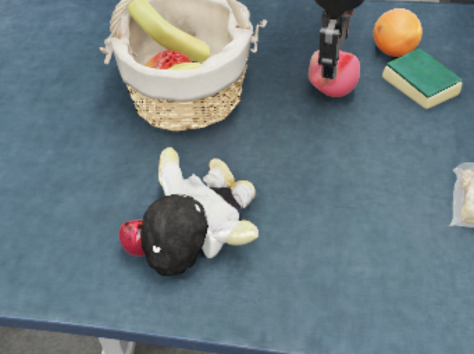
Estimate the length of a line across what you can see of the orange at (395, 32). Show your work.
Real size ≈ 7.7 cm
Opposite edges: (375, 43), (419, 21)
Apparent size = √((419 − 375)² + (43 − 21)²) = 49 px
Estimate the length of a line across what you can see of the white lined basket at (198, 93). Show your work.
Real size ≈ 20.6 cm
Opposite edges: (110, 27), (244, 73)
Apparent size = √((244 − 110)² + (73 − 27)²) = 142 px
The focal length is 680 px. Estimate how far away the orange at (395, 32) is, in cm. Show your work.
Distance from the camera = focal length × real size / apparent size = 680 × 7.7 / 49 = 106.9 cm
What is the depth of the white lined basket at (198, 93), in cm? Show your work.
Distance from the camera = focal length × real size / apparent size = 680 × 20.6 / 142 = 98.6 cm
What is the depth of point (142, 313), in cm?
82.5
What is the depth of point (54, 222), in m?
0.928
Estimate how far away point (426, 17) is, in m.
1.198
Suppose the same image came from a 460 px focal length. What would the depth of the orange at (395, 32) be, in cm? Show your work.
Distance from the camera = focal length × real size / apparent size = 460 × 7.7 / 49 = 72.3 cm
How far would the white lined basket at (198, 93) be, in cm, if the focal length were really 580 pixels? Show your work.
Distance from the camera = focal length × real size / apparent size = 580 × 20.6 / 142 = 84.1 cm
